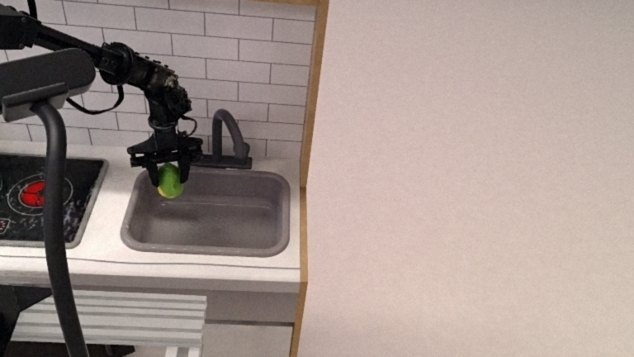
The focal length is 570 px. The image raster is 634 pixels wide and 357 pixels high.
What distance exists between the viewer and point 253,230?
0.93 m

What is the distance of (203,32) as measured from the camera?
828 millimetres

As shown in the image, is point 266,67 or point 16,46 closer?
point 16,46

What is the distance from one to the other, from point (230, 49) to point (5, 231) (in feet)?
1.35

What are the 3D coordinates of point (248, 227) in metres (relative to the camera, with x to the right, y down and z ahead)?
(-0.112, 0.080, 0.931)

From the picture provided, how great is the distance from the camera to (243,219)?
37.14 inches

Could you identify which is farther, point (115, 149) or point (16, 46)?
point (115, 149)

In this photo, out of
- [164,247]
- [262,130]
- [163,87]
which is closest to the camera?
[163,87]

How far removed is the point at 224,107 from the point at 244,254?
9.86 inches

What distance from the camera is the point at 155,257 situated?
80.0 cm

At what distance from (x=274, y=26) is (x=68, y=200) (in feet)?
1.32

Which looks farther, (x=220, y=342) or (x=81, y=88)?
(x=220, y=342)

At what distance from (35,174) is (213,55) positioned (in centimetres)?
33.9

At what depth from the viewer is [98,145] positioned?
96.3 centimetres

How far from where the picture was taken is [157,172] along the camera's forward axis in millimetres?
794

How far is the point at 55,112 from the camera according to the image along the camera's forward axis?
366mm

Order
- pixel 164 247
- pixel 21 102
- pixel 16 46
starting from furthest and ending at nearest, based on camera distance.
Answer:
pixel 164 247, pixel 16 46, pixel 21 102

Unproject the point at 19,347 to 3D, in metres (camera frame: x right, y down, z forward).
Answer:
(-0.450, 0.255, 0.859)

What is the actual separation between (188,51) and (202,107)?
0.10 m

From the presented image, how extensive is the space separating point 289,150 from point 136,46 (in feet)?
0.98

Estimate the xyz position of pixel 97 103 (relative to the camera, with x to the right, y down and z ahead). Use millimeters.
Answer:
(-349, -119, 907)

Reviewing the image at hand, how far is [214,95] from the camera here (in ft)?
2.96

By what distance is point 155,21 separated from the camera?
0.81 metres
